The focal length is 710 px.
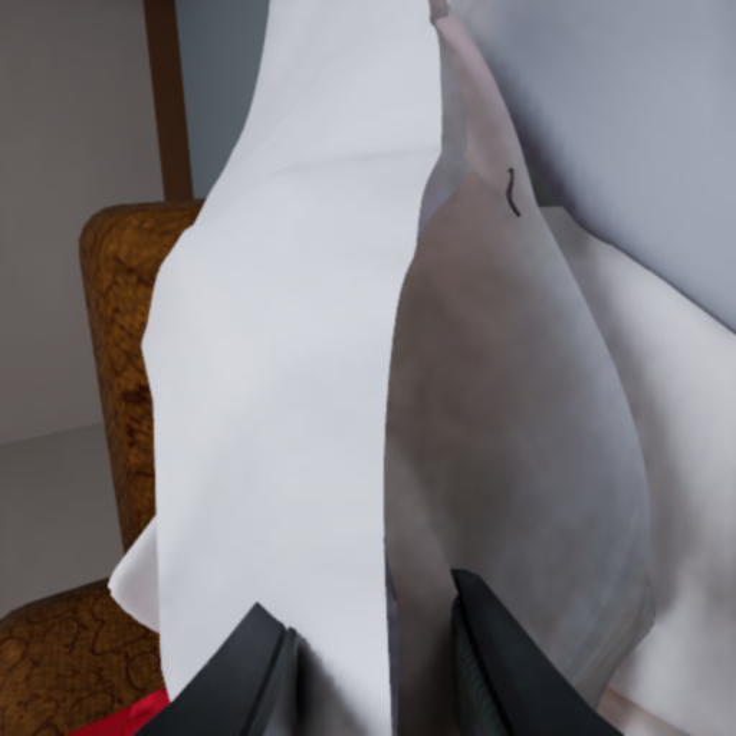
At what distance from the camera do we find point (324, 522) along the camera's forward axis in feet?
0.241

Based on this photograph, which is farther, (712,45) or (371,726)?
(712,45)

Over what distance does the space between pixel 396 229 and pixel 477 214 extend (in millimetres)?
39

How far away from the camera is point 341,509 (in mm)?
72

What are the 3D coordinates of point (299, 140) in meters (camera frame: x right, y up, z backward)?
(-0.020, 0.068, -0.210)

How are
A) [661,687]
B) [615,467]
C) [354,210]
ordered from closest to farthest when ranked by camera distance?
[354,210]
[615,467]
[661,687]

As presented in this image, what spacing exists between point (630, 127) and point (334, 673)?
0.959ft

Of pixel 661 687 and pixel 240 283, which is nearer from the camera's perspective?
pixel 240 283

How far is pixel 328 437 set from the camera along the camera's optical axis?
0.076 meters

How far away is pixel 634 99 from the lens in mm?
291

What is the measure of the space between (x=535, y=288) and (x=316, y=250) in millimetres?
74

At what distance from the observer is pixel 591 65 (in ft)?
0.963

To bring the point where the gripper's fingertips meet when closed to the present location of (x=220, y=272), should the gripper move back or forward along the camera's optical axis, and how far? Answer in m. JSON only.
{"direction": "forward", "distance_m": 0.018}

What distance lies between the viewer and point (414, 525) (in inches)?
3.28

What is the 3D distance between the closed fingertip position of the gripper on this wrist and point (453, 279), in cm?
5.3

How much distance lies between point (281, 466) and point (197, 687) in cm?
2.5

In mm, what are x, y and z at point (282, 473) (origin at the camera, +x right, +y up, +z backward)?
(-10, -12, -80)

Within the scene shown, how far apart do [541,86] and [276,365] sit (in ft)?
0.966

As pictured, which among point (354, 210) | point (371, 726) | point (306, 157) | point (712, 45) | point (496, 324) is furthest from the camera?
point (712, 45)

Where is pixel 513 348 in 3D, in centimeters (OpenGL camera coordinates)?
(3.0, 0.4, -14.4)

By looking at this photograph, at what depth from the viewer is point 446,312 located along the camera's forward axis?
0.110 meters

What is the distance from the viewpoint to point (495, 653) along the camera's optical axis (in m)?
0.072

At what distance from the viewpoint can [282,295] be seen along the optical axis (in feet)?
0.317

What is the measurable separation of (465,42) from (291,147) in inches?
3.25

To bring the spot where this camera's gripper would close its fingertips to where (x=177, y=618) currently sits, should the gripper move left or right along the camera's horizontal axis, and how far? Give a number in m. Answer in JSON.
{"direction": "left", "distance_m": 0.027}

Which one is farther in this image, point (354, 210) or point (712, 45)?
point (712, 45)

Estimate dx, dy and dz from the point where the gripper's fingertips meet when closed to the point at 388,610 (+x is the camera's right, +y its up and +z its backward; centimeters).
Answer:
(1.4, -13.4, -39.3)
